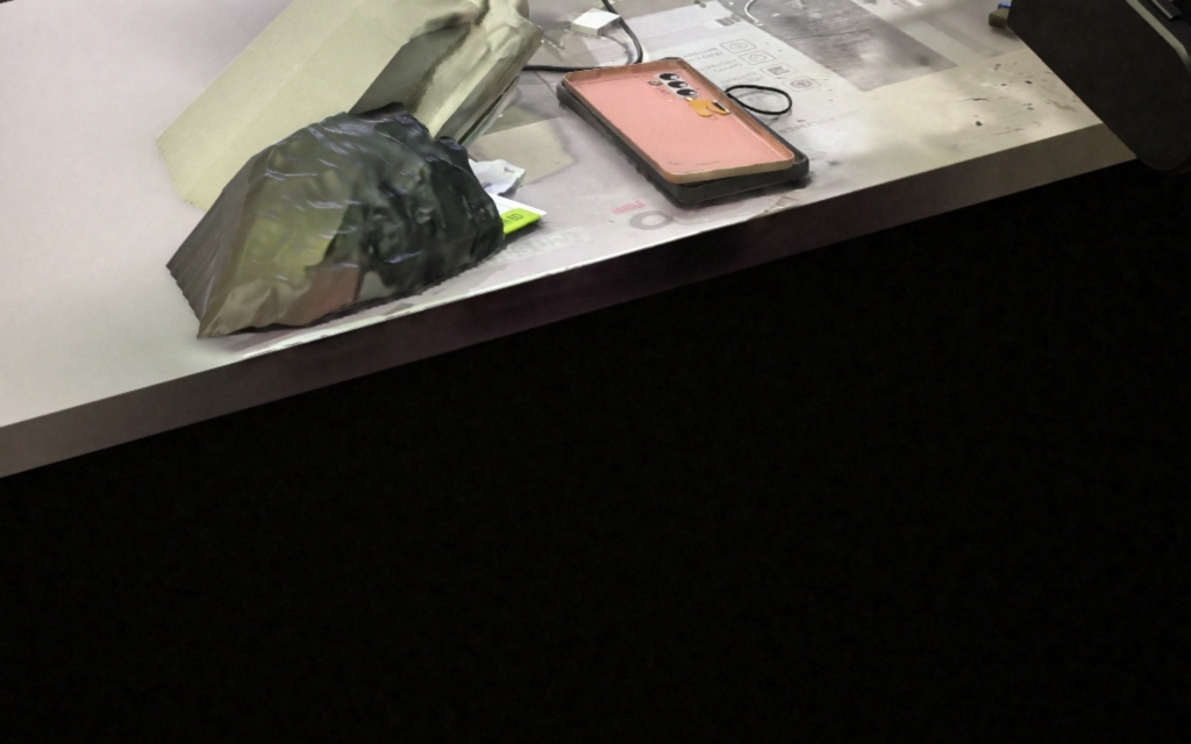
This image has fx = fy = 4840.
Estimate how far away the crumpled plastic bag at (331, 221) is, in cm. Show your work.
Actual size ≈ 18.1 cm
Endpoints: (180, 288), (468, 161)
Size in the image = sqrt((468 - 180)^2 + (288 - 161)^2) = 315 px
Depth = focal length * actual size / size in the image = 4840 * 18.1 / 315 = 278.1 cm
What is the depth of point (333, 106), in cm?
270.4
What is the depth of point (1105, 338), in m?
2.895
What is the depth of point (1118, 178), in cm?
285.0
